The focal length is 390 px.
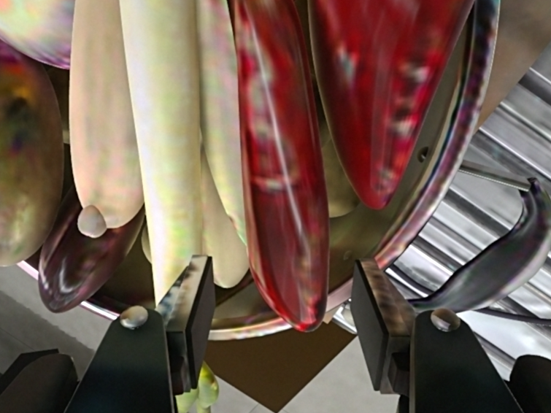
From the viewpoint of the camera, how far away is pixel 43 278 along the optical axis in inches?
7.01

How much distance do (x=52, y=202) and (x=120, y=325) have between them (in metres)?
0.121

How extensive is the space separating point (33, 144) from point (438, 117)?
0.571 feet

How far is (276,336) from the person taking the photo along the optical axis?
0.619m

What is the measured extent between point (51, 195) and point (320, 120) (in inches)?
4.94

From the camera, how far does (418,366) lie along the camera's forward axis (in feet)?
0.231

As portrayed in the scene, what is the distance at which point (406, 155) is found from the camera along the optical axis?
0.459ft

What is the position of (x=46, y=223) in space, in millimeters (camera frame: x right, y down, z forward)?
(-104, 8, 175)

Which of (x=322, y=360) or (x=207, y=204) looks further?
(x=322, y=360)

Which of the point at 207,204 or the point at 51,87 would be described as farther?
the point at 51,87

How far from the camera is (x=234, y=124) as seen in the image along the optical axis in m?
0.128

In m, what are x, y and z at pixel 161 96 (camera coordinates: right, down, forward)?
(-0.033, -0.032, 0.115)

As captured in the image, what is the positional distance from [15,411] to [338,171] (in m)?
0.159

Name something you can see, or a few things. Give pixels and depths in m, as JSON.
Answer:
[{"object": "long scallion", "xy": [182, 75], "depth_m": 0.115}, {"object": "red pepper", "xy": [263, 60], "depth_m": 0.112}]

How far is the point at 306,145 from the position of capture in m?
0.119

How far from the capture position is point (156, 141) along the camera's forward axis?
0.122m

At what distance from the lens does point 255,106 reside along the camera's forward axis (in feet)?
0.390

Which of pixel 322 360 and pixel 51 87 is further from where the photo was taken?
pixel 322 360
